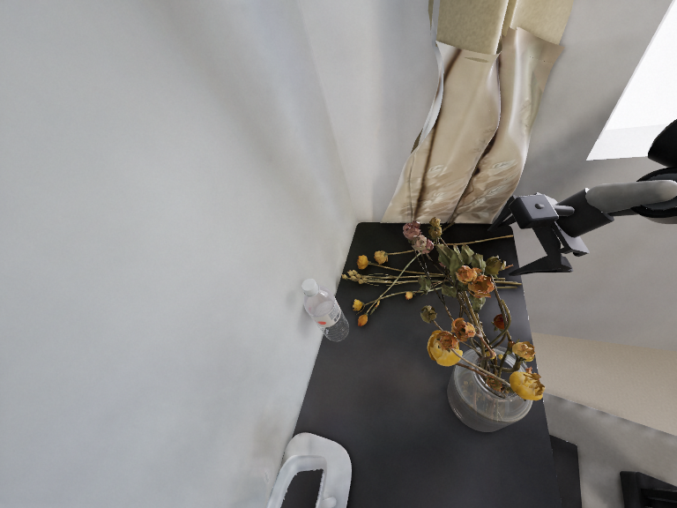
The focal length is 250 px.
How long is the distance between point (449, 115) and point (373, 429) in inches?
23.47

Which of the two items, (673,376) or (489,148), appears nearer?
(489,148)

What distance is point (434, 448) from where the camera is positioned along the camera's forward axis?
0.439m

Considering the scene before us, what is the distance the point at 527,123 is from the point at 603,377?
1156 mm

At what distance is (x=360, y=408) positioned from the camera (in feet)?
1.660

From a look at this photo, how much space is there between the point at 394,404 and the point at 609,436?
81.2cm

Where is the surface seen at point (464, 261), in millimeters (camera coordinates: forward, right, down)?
(229, 117, 7)

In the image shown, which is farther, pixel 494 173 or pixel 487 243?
pixel 487 243

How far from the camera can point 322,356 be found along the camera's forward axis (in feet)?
1.947

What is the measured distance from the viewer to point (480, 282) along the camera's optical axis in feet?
0.653

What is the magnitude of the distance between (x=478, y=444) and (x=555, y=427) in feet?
2.104

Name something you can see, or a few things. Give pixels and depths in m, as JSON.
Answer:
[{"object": "leafy dried flower stem", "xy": [450, 256], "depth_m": 0.238}, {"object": "dried flower spray", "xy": [411, 230], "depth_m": 0.267}, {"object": "clear water bottle", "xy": [323, 310], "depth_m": 0.483}, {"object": "beige curtain", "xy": [469, 48], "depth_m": 0.350}, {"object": "yellow rose", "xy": [524, 386], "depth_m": 0.257}]

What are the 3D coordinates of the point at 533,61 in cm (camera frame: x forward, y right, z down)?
(43.1, 34.0, -33.5)

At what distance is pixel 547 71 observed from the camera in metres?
0.442

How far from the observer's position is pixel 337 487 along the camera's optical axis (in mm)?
434

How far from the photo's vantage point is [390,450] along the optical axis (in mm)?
453

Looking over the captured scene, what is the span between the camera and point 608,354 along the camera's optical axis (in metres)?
1.043

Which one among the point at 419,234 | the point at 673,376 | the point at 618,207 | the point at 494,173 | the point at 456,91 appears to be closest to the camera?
the point at 419,234
